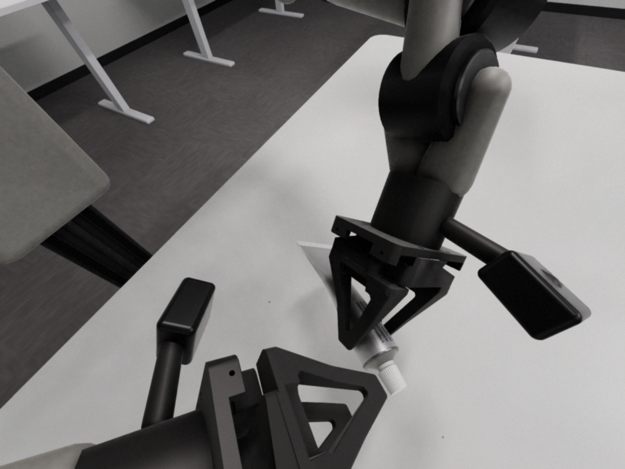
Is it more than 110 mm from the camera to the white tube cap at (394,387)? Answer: Yes.
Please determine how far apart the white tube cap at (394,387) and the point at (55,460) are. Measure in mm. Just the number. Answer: 186
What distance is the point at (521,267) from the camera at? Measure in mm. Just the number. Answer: 130
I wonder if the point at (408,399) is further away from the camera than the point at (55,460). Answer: Yes.
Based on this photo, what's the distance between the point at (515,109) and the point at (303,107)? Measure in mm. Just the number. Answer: 478
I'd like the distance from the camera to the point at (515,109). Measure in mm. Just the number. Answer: 570
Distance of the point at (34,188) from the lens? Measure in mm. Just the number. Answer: 310
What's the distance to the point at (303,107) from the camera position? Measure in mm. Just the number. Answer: 619
